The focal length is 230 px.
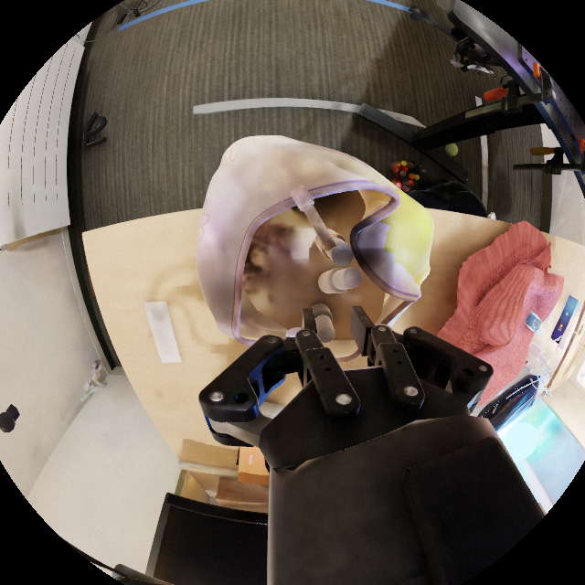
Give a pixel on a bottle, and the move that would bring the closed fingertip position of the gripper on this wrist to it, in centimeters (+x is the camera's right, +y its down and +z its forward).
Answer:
(336,285), offset (0.3, -2.5, -0.4)

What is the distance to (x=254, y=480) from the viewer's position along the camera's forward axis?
1.064ft

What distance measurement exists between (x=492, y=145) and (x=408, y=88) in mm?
599

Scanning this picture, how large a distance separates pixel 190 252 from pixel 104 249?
0.437ft

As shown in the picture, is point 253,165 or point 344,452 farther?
point 253,165

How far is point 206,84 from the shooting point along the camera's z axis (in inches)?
26.94

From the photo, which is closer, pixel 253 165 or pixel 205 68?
pixel 253 165

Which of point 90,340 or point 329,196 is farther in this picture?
point 90,340

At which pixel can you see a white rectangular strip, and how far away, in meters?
(162, 343), 0.281 meters

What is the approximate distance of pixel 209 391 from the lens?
82mm

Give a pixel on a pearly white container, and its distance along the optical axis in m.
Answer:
(261, 193), 0.124 m

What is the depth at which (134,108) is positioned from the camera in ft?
2.24

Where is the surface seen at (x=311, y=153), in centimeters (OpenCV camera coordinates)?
(1.1, -7.8, 11.4)

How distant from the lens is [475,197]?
0.73 m

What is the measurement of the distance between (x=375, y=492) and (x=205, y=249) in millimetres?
169

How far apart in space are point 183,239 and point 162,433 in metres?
0.41

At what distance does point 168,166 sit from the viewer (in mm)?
824

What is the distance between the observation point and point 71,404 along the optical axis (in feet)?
2.49

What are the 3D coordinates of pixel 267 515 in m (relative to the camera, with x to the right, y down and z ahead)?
(-0.034, 0.304, 0.213)

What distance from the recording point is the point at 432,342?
0.11 metres
